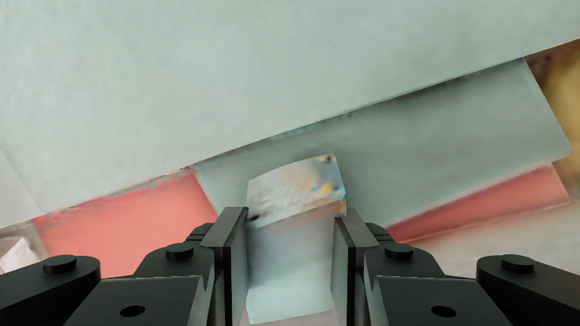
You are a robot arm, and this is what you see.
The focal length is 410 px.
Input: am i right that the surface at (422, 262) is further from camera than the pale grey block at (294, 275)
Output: no
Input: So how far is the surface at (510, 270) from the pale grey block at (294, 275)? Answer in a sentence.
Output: From the surface at (510, 270) to the pale grey block at (294, 275) it is 5.7 centimetres.
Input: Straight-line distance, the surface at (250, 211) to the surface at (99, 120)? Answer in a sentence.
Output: The estimated distance from the surface at (99, 120) to the surface at (250, 211) is 5.6 centimetres.
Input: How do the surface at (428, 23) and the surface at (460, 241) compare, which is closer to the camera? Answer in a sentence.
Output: Of the surface at (428, 23) and the surface at (460, 241), the one in front from the camera's view is the surface at (428, 23).
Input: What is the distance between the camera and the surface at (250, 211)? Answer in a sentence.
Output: The surface at (250, 211) has a depth from the camera of 11.0 centimetres.
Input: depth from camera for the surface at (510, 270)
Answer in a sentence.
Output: In camera coordinates, the surface at (510, 270) has a depth of 6.5 centimetres.
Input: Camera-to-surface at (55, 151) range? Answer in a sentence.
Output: The estimated depth of the surface at (55, 151) from the camera is 12.8 centimetres.
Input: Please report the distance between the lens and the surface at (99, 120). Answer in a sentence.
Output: The camera is separated from the surface at (99, 120) by 12.4 centimetres.
